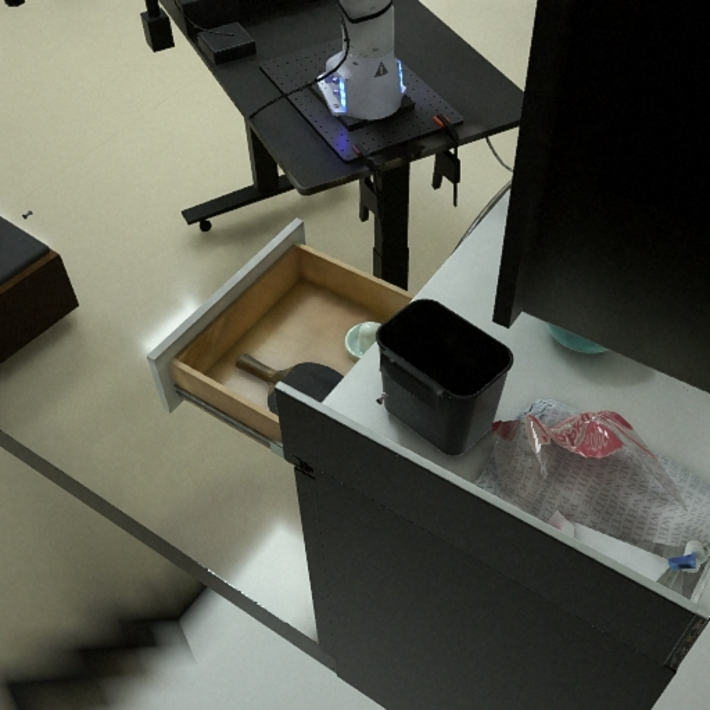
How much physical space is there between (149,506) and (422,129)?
120.1cm

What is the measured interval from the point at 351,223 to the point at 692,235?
2359 millimetres

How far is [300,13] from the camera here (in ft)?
7.467

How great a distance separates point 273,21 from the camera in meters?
2.250

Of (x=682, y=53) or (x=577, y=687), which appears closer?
(x=682, y=53)

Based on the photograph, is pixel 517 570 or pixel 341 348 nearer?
pixel 517 570

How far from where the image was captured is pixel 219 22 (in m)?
2.213

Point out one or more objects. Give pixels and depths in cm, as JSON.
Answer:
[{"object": "black bin", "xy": [465, 379], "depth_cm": 136.6}]

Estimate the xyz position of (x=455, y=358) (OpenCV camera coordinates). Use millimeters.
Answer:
(158, 5, 1355)

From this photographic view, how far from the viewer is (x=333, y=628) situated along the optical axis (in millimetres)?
1770

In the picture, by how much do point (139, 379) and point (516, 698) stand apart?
1.533 meters

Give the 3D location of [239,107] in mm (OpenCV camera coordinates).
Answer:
(-270, -576, 2002)

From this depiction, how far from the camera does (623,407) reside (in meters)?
1.381

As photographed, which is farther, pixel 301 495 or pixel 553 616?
pixel 301 495

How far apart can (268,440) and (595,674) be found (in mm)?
653

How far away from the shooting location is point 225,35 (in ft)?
6.867

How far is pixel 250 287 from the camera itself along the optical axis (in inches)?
66.43

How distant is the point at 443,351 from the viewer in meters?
1.369
